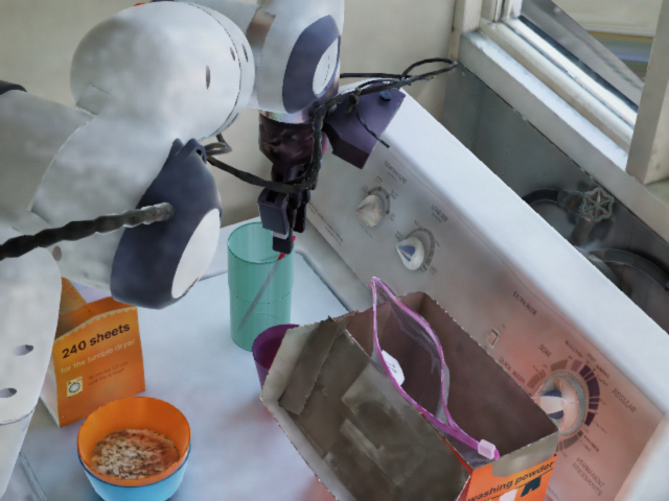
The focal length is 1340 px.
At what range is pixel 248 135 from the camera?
1802 mm

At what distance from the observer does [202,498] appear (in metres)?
1.419

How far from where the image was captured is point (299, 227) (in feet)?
4.983

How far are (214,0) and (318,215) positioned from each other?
54.6 centimetres

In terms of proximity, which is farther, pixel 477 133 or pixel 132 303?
pixel 477 133

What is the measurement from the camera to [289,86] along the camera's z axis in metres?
1.232

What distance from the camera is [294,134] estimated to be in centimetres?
138.0

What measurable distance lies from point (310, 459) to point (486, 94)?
2.442 feet

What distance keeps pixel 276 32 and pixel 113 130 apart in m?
0.360

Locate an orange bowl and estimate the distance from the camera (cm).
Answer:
(130, 412), 145.2 cm

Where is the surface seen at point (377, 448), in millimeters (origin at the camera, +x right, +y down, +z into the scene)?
(40, 185, 1250)

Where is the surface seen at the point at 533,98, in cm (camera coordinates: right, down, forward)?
(26.0, -19.9, 175.1)

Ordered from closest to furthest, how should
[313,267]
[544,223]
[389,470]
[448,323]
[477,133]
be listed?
[389,470] < [448,323] < [544,223] < [313,267] < [477,133]

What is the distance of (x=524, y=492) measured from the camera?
125.9cm

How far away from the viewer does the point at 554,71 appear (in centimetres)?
176.1

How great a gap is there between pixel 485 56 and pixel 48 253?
1.063 meters

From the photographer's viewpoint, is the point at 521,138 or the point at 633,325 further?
the point at 521,138

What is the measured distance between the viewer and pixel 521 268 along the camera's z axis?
146.7 centimetres

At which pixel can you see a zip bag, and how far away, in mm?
(407, 355), 1371 mm
